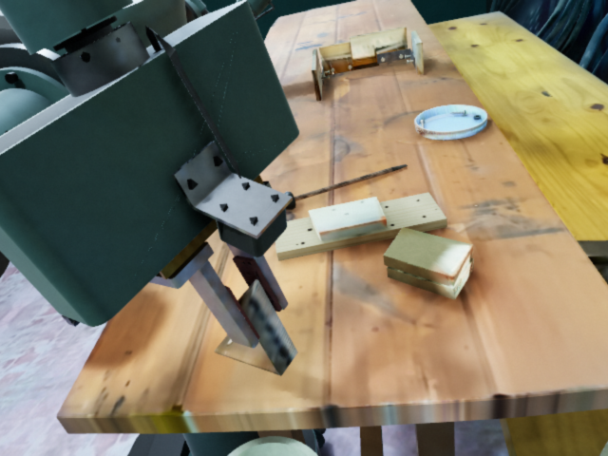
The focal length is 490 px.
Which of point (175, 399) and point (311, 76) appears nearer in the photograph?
point (175, 399)

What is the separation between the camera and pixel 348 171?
2.153ft

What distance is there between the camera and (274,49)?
1334mm

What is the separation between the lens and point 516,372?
13.91 inches

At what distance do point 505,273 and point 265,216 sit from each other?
30.7 cm

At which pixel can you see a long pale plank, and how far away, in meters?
(403, 211), 0.531 meters

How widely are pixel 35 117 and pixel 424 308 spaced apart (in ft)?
1.08

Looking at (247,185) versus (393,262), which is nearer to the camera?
(247,185)

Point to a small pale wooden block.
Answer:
[333, 218]

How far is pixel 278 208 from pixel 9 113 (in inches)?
13.37

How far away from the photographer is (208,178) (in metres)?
0.22

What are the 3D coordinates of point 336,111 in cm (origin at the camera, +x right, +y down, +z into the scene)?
(5.7, -20.2, 85.1)

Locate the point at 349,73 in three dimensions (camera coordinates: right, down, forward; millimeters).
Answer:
(94, -321, 1023)

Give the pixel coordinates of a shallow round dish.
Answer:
(448,127)

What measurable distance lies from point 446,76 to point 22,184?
2.814 ft

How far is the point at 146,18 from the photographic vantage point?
0.56 m

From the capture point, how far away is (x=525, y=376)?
35.0cm

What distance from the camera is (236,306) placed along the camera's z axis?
0.26m

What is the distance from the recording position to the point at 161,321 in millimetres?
464

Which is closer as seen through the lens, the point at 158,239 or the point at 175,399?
the point at 158,239
